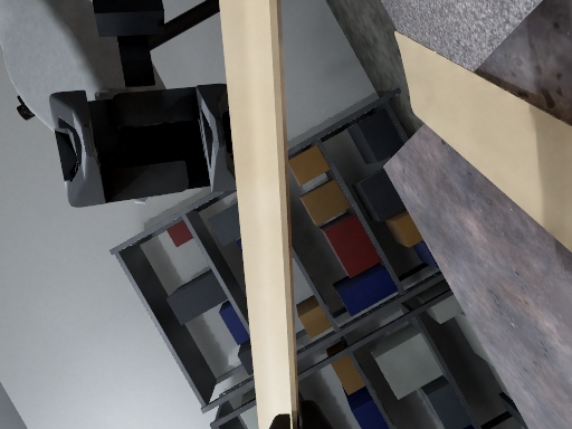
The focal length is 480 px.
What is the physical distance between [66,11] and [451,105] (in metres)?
0.35

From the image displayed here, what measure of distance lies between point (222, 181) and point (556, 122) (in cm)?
21.4

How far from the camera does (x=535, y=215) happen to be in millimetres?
391

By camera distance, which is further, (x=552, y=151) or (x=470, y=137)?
(x=470, y=137)

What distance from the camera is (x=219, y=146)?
242 millimetres

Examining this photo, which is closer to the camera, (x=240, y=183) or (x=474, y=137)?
(x=240, y=183)

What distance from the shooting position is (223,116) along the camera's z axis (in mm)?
312

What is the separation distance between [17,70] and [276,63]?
453 millimetres

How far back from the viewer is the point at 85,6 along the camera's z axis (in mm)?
447

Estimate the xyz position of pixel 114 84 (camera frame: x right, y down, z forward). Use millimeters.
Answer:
(-146, -111, 411)

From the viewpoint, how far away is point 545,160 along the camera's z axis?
34.7cm

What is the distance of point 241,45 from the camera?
0.15 m

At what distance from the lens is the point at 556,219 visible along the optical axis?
0.37 m

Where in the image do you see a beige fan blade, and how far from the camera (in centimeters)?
(255, 76), 13.4 centimeters

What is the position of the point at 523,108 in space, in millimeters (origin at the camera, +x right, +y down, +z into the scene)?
(166, -74, 339)

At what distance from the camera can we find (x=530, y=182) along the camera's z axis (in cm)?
38.3

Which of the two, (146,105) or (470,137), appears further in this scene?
(470,137)
